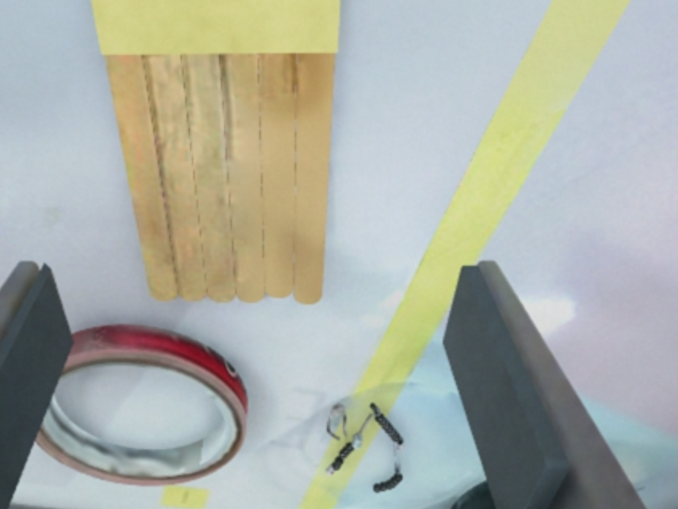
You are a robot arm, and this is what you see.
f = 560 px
How far do you reckon the red tape roll at pixel (x=155, y=350) is from the black bead bracelet at pixel (x=393, y=432)? In centimetres, please.
10.7 cm

Could you estimate how far the popsicle stick panel at pixel (x=153, y=28) is from the camera? In centimetres, please.
Looks like 13.2 cm.

i need the depth for the surface at (x=596, y=475)
In centimetres, please.
About 7.6 cm from the camera.

From the camera, how far is the red tape roll at pixel (x=155, y=350)? In centimetres, please.
It's about 18.6 cm away.

how far away is the surface at (x=556, y=464) from the popsicle stick panel at pixel (x=153, y=28)
In centimetres, please.
Best guess: 12.3 cm.

The black bead bracelet at pixel (x=393, y=432) is how far from the camera? In centimetres, please.
It's 23.7 cm away.

For my depth test, please say which of the surface at (x=150, y=358) and the surface at (x=297, y=102) is the farther object.
Farther: the surface at (x=150, y=358)

Now find how far the surface at (x=169, y=168) is from the surface at (x=158, y=198). In centimetres, please.
About 1.1 cm apart.

